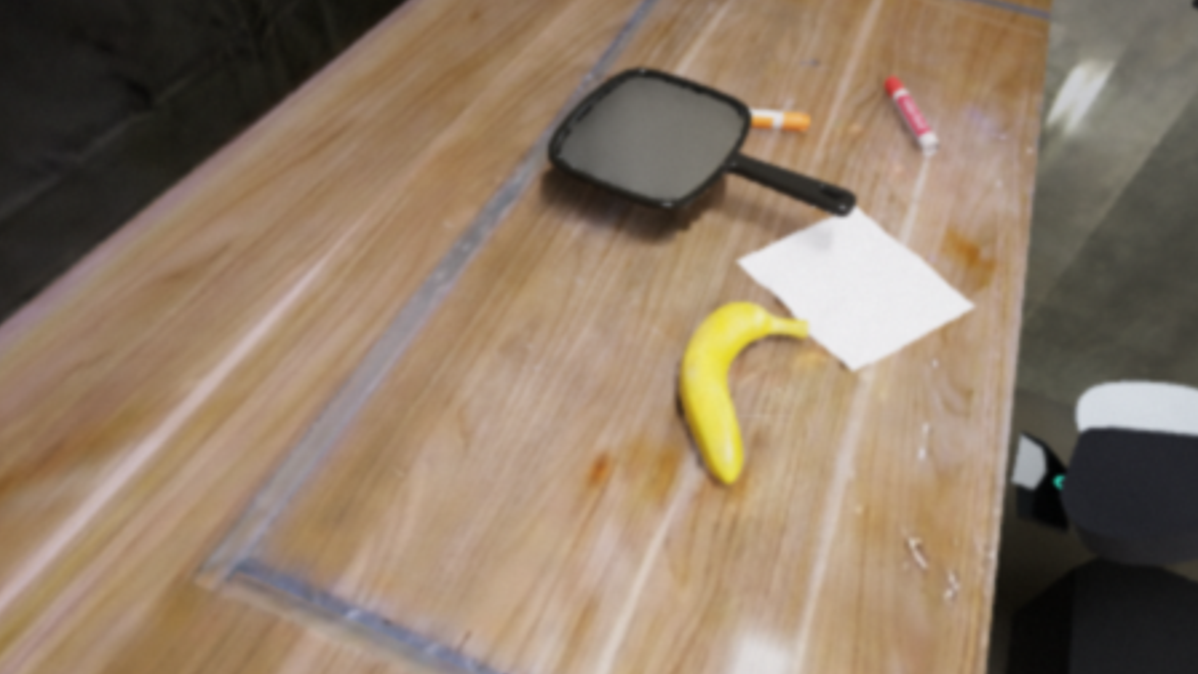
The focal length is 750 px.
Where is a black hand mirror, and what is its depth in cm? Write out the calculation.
Location: (699, 132)
Edge pixels: (572, 111), (855, 205)
Apparent span = sqrt((855 - 572)**2 + (205 - 111)**2) = 298 px
Real span ~ 26.9 cm
Depth = focal length * real span / apparent span = 750 * 26.9 / 298 = 67.7 cm
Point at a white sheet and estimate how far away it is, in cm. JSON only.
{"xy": [894, 295], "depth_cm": 65.4}
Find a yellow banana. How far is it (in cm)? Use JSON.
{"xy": [715, 402], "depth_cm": 52.8}
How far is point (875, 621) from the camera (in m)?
0.477
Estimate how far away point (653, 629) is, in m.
0.464
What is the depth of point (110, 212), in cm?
62.0
